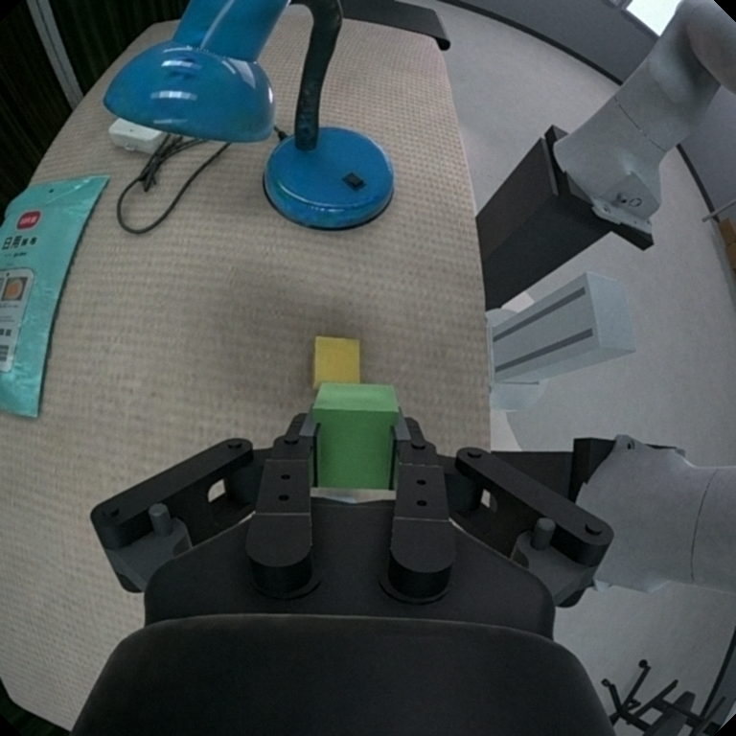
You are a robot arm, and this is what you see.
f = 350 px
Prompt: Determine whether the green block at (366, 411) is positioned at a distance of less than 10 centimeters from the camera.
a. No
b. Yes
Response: a. No

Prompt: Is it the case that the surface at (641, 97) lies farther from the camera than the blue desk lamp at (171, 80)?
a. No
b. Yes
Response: b. Yes

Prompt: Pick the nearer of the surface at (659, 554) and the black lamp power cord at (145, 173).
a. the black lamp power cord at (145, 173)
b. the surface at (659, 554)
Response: b. the surface at (659, 554)

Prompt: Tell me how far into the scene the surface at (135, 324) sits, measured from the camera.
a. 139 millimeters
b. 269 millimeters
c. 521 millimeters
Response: b. 269 millimeters

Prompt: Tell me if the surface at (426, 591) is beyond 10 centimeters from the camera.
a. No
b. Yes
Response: a. No

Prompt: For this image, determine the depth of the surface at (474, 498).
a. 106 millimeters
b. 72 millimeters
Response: a. 106 millimeters

